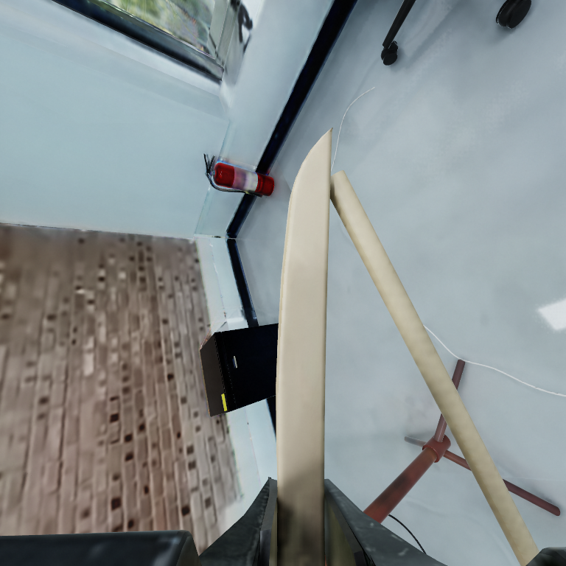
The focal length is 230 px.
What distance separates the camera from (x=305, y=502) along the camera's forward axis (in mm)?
80

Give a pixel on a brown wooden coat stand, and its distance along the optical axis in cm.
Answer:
(436, 447), 64.6 cm

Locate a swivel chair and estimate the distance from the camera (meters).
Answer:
(390, 50), 0.868 meters

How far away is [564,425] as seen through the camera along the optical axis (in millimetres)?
576

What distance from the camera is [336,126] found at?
1.16m

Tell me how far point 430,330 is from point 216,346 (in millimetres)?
1019

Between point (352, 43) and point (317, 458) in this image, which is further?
point (352, 43)

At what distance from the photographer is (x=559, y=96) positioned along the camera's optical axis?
22.46 inches

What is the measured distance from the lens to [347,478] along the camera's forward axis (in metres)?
1.15

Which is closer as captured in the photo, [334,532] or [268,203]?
[334,532]

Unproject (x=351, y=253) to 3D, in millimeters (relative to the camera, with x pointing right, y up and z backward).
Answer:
(327, 143, -1102)

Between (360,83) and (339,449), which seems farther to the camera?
(339,449)

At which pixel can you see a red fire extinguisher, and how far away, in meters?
(238, 177), 1.477 meters

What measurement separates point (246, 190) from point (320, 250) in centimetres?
163.9

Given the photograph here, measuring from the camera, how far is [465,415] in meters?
0.08

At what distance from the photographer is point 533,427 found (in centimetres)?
62.0

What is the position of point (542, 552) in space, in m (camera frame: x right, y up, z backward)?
(0.019, -0.019, -0.016)

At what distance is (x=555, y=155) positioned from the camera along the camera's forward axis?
57.9cm

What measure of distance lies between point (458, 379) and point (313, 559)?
2.813 feet

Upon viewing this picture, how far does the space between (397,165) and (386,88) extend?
1.094 feet
